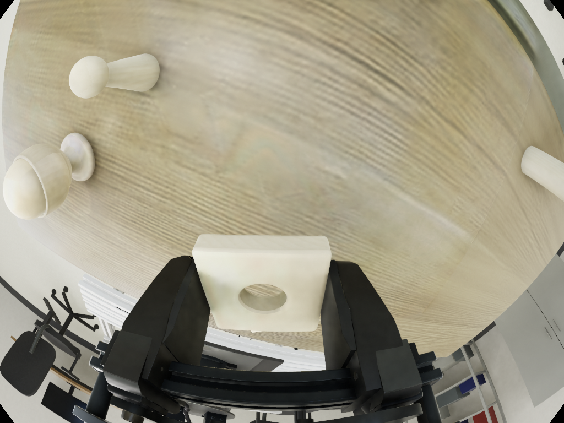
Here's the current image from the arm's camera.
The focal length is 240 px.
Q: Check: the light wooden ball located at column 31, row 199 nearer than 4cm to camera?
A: No.
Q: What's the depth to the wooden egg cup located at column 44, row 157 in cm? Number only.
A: 8.8
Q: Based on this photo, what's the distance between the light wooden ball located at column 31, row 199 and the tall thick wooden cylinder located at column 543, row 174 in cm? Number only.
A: 37.0
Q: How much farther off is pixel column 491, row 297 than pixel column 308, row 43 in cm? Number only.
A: 13.4
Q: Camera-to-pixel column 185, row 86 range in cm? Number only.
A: 11.8
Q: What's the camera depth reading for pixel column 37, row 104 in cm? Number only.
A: 10.8
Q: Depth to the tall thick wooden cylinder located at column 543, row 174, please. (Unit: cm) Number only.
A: 10.7
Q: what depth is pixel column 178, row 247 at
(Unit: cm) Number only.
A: 18.1
